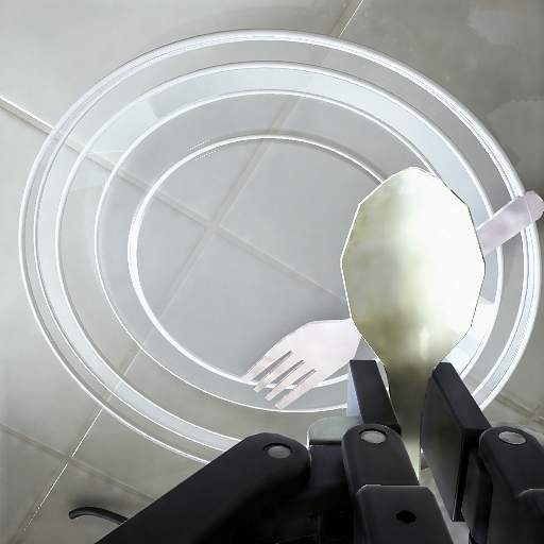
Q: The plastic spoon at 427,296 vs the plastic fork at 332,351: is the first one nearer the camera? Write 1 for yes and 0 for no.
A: 1
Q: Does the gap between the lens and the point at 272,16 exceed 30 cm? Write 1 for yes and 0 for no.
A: 0
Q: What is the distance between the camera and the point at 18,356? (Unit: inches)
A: Depth: 11.3 in.
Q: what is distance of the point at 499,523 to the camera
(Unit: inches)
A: Close to 4.4 in.
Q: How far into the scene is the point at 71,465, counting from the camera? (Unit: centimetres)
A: I'd estimate 32.2 cm.
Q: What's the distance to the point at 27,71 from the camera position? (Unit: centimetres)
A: I'd estimate 22.1 cm.
